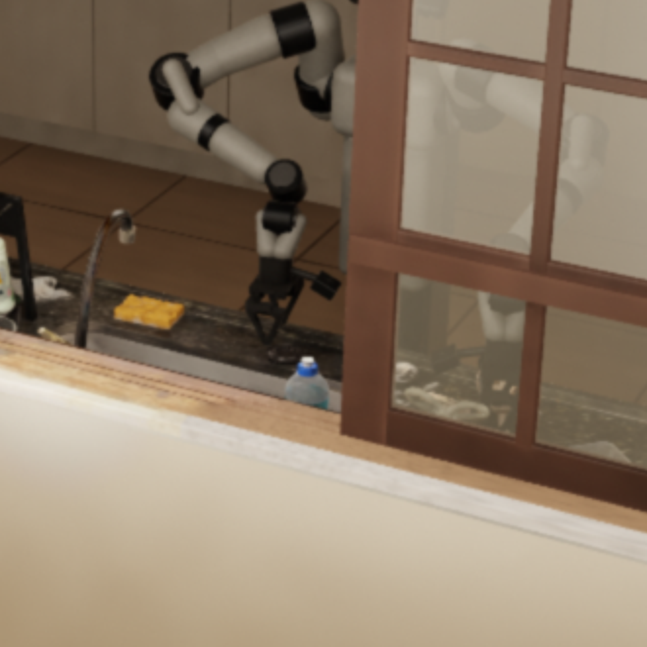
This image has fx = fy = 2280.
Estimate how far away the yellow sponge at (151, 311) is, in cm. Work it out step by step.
Physical span ≈ 11.0 cm
Opposite edges: (118, 305), (178, 317)
Apparent span = sqrt((178 - 118)^2 + (317 - 305)^2) = 61 px
Distance from the camera = focal length * physical span / apparent span = 2280 * 11.0 / 61 = 411.1 cm
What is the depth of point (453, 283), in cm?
297.5
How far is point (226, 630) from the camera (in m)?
3.29
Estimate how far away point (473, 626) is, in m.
3.09
